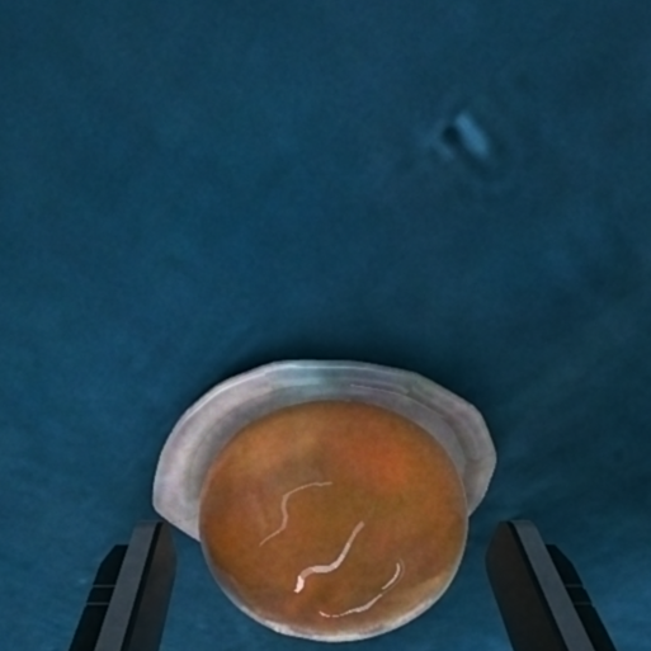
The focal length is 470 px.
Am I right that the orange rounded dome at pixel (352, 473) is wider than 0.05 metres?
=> yes
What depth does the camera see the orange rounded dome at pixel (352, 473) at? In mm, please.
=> around 99 millimetres
